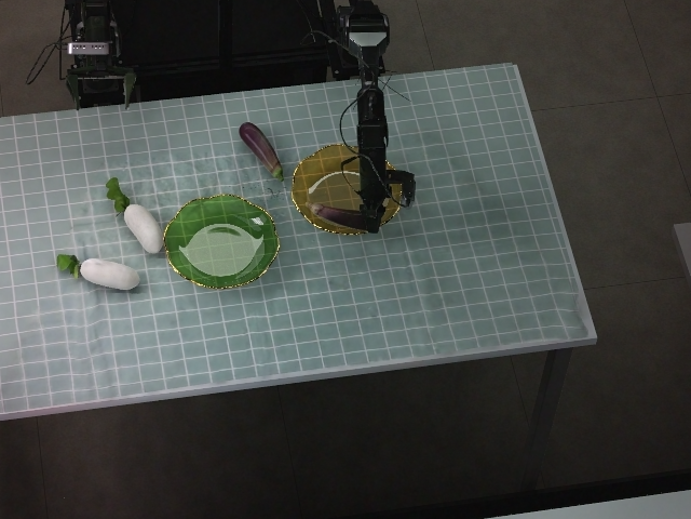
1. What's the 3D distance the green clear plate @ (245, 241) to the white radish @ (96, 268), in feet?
approx. 1.1 ft
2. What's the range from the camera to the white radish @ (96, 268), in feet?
approx. 14.1 ft
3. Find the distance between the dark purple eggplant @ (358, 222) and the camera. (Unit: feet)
approx. 14.3 ft
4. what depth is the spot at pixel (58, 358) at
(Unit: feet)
approx. 13.9 ft
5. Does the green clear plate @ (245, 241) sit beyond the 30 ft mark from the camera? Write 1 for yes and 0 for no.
0
